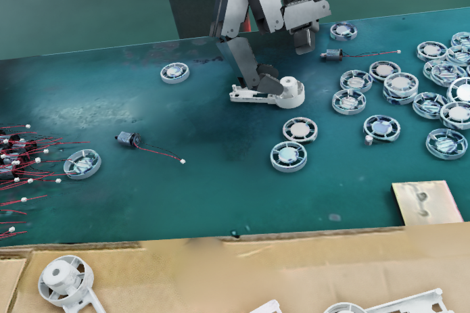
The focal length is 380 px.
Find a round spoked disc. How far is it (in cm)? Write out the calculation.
Pixel: (383, 126)
Opposite edges: (363, 129), (400, 129)
Size in pixels = 400 − 363 = 37 px
Actual size ≈ 3.9 cm
Depth = focal length × actual size / size in pixels = 380 × 3.9 / 37 = 40.1 cm
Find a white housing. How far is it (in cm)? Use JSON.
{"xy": [57, 272], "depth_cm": 31.8}
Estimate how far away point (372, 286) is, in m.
0.294
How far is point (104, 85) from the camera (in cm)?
53.6
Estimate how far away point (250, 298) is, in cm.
30.4
